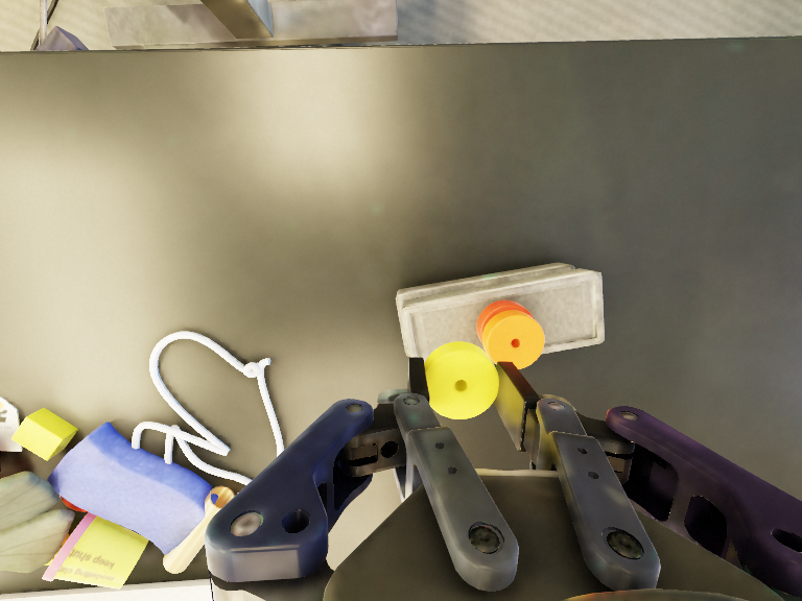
To reach the white cord at (216,447), how far do I go left or right, up or down, forward or back? Answer in a sentence.
Head 18.1 cm to the left, 11.9 cm down and 11.3 cm forward.
How far is the small yellow block at (40,436) displaced vertically from the end effector's aim, in the end effector frame? Answer in a sentence.
The small yellow block at (40,436) is 10.0 cm down.
What forward distance along the tool axis separates the fingertips from the blue block at (124,481)? Tell me briefly.
Close to 9.4 cm.
